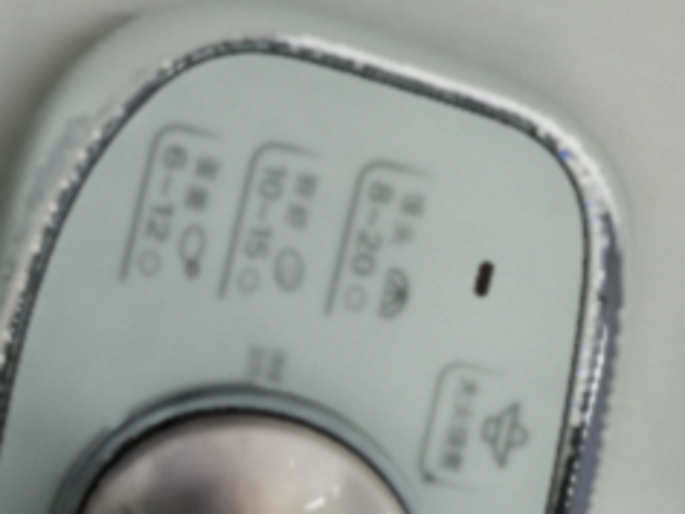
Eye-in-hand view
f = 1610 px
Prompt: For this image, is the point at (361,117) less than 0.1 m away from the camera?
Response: No.

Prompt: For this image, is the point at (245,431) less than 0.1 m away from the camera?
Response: No.

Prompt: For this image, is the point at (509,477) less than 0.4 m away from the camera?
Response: Yes.

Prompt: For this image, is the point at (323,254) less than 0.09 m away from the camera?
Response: No.

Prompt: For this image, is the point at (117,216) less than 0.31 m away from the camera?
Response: Yes.

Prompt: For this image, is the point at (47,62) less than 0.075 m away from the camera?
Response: No.

